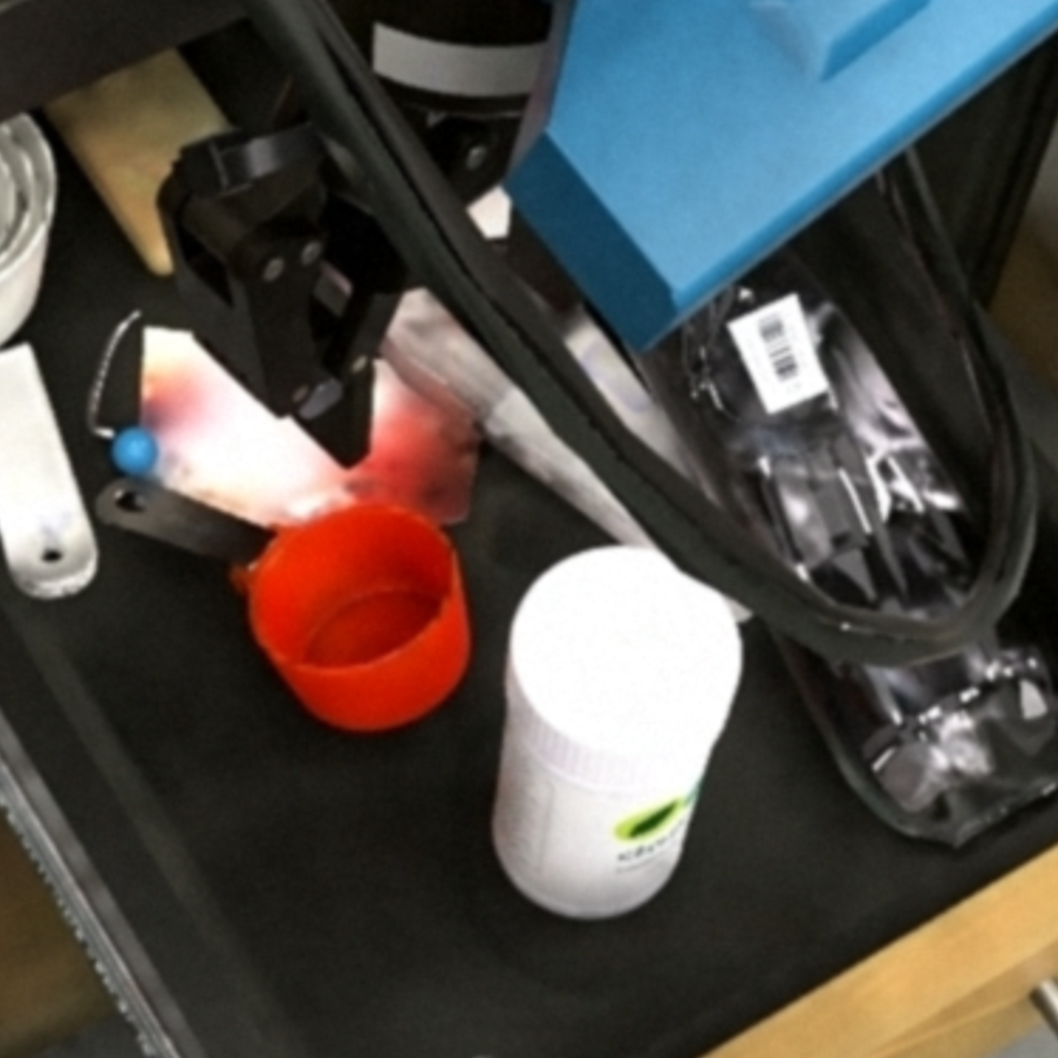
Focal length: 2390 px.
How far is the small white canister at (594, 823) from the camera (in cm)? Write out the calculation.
Actual size ≈ 4.8 cm
Edges: (495, 801), (681, 842)
Apparent size = sqrt((681 - 495)^2 + (842 - 801)^2) = 190 px
Depth = focal length * actual size / apparent size = 2390 * 4.8 / 190 = 60.4 cm
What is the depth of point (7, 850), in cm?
103.1
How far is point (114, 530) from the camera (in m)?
0.67
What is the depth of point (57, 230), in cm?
71.3
